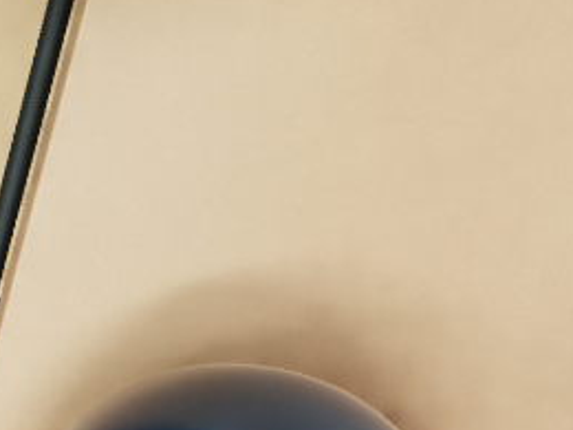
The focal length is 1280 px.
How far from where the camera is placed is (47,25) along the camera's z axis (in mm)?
243

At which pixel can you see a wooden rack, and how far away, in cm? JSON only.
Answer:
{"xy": [549, 115], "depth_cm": 27.2}

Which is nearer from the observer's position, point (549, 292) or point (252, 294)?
point (252, 294)

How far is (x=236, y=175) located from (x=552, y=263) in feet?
0.253

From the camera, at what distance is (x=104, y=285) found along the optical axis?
9.89 inches

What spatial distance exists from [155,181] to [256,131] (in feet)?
0.073

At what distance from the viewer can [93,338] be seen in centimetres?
25.4

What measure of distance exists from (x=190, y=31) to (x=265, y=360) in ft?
0.231

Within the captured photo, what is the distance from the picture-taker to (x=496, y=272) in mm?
279

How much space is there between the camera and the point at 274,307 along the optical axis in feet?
0.867

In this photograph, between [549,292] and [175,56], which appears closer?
[175,56]

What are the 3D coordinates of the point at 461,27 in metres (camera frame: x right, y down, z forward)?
(0.035, -0.038, 0.260)

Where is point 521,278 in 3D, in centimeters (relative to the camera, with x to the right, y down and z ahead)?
(5.2, 1.4, 28.2)

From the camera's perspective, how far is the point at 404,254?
0.888 ft

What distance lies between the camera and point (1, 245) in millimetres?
251

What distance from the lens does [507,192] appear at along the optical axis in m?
0.274
